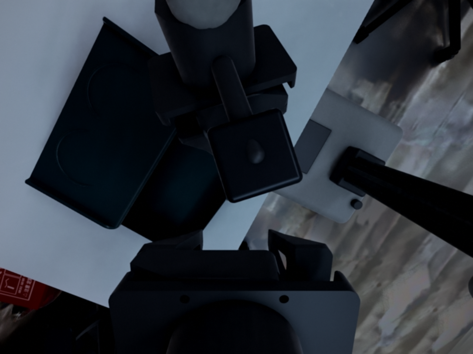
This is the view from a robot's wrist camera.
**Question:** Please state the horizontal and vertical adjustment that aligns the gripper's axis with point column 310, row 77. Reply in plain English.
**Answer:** Move 11.7cm to the right and 15.4cm up.

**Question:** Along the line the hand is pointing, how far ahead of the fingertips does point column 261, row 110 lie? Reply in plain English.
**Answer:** 0.7cm forward.

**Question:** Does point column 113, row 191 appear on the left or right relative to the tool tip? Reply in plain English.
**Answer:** Left, as far as I can tell.

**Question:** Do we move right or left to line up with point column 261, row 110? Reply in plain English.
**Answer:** Easy: right.

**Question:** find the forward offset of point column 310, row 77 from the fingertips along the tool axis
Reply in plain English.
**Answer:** About 21.4cm.

